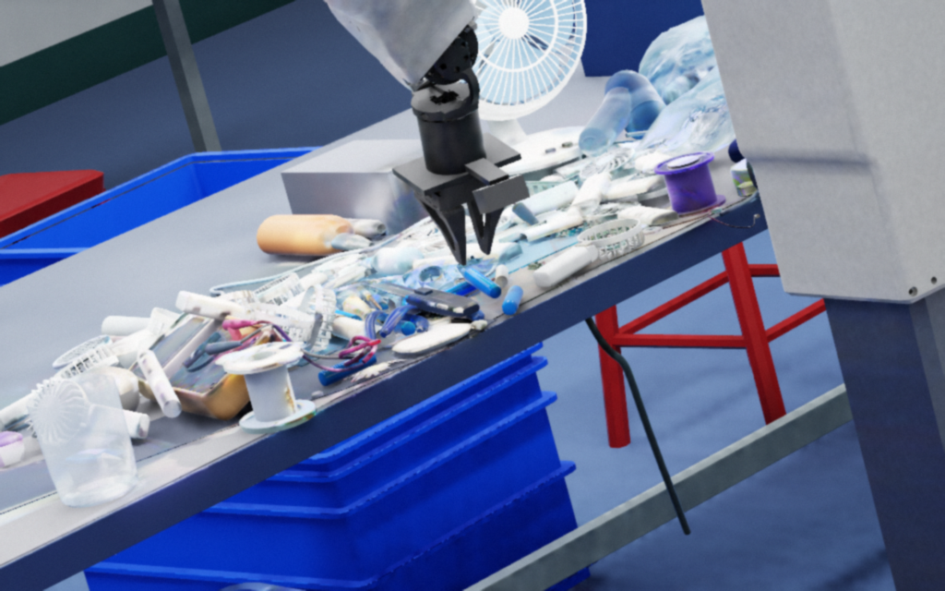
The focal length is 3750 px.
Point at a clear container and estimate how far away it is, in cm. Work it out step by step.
Location: (84, 428)
Endpoints: (43, 455), (127, 428)
Size in the image = sqrt((127 - 43)**2 + (455 - 428)**2) = 88 px
Actual size ~ 7.4 cm
Distance from the camera = focal length * actual size / size in the image = 3750 * 7.4 / 88 = 315.3 cm
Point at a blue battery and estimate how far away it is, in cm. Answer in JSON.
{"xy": [472, 273], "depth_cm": 352.0}
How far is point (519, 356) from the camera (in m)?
4.914
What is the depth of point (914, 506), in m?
3.079
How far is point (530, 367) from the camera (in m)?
4.936
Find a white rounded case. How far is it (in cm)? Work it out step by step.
Location: (407, 346)
Endpoints: (396, 352), (471, 324)
Size in the image = sqrt((471 - 396)**2 + (352 - 324)**2) = 80 px
Actual size ~ 7.5 cm
Distance from the camera = focal length * actual size / size in the image = 3750 * 7.5 / 80 = 351.6 cm
